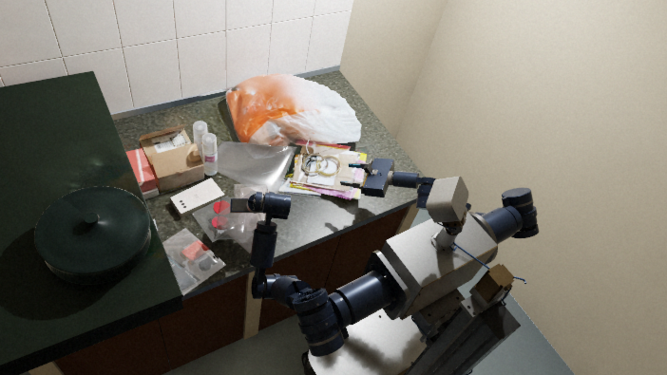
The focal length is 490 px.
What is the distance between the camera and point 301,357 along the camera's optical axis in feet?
7.414

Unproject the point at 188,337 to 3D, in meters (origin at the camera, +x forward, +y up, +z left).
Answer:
(2.026, -0.620, 0.598)

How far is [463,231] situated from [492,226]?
0.149 m

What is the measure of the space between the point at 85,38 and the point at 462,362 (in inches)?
64.22

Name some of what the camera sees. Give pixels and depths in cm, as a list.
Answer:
- brown paper envelope (346, 175): 197.3 cm
- dark round container (68, 227): 128.1 cm
- brown cardboard box (179, 160): 179.3 cm
- large empty clear plastic bag (254, 163): 191.2 cm

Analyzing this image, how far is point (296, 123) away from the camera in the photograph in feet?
6.429

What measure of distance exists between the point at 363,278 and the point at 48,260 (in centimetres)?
80.6

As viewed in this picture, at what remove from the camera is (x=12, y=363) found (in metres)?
1.155

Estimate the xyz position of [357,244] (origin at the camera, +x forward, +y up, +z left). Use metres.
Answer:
(2.185, -0.255, -0.109)

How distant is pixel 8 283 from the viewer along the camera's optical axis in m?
1.258

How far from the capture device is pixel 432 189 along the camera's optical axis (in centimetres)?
126.2

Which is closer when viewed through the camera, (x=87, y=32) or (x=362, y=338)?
(x=87, y=32)

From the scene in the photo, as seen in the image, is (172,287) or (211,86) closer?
(172,287)

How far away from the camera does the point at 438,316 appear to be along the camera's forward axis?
4.788 ft

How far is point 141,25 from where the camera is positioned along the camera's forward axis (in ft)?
5.784

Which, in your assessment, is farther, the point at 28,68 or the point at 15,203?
the point at 28,68

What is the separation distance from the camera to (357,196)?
192.5 centimetres

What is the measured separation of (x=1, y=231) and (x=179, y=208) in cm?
54.9
